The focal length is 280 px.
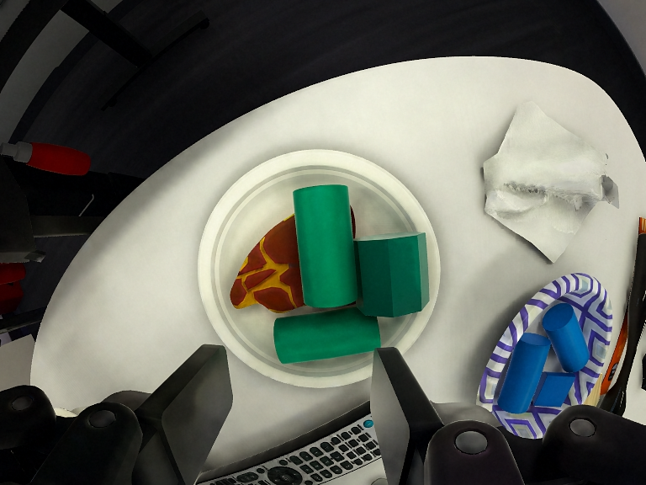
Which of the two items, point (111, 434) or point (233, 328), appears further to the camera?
point (233, 328)

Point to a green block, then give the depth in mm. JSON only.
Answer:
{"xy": [394, 256], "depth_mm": 131}

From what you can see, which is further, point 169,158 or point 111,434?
point 169,158

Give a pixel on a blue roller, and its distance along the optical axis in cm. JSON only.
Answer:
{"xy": [569, 341], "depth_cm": 14.5}

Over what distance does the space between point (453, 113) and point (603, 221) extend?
0.616 feet

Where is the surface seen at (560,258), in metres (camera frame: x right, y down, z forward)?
(0.197, 0.013, 0.172)

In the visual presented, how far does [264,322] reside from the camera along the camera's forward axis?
0.179 meters

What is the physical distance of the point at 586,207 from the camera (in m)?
0.162

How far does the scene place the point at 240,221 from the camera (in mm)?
169

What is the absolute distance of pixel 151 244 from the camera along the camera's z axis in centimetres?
18.1

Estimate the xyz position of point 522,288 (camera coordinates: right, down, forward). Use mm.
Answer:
(154, 35, 175)

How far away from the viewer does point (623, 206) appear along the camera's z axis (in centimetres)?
16.5

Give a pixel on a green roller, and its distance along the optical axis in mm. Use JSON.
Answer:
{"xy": [318, 233], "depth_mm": 133}

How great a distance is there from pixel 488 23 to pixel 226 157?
4.662 feet

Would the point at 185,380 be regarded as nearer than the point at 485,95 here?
Yes

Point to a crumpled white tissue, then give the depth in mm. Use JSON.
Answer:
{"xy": [553, 205], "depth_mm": 166}

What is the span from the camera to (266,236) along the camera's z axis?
0.161 meters

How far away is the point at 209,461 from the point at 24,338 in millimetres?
1764

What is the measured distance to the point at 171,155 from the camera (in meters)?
0.925

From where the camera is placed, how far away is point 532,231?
0.168 metres

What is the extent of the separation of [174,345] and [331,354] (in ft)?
0.417
